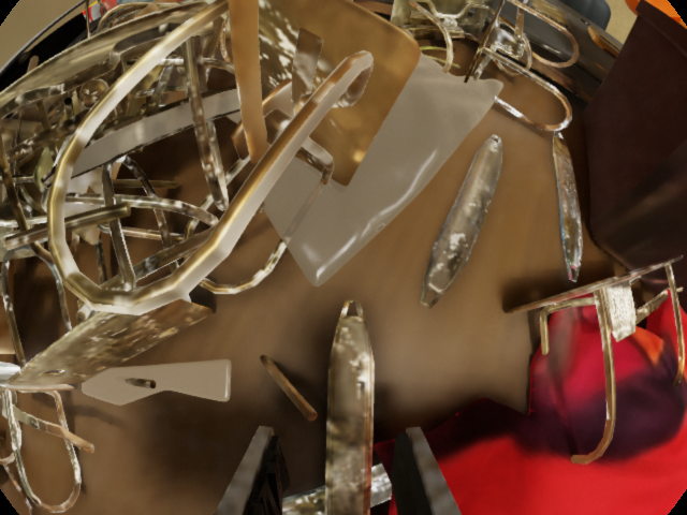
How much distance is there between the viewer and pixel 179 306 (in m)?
0.087

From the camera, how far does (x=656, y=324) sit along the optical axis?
0.306 feet

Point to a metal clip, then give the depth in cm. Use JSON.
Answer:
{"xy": [59, 387], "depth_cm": 8.5}

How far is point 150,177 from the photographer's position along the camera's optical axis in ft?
0.468

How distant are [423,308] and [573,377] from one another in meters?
0.081

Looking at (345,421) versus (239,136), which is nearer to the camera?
(239,136)

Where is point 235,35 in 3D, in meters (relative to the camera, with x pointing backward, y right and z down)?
(-0.036, -0.018, -0.038)

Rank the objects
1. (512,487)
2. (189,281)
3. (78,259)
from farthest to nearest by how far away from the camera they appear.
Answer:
1. (78,259)
2. (512,487)
3. (189,281)

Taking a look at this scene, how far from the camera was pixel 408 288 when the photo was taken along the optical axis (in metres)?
0.120

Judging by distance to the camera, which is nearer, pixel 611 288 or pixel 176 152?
pixel 611 288

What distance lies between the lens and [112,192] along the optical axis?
0.075m

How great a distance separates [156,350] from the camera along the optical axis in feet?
0.357

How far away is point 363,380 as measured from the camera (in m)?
0.101

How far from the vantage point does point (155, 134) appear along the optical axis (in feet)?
0.276

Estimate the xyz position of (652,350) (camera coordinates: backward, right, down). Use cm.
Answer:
(-7.9, 15.9, 4.8)

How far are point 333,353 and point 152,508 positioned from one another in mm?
129

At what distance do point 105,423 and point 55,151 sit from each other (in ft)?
0.444

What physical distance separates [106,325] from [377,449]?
0.335 ft
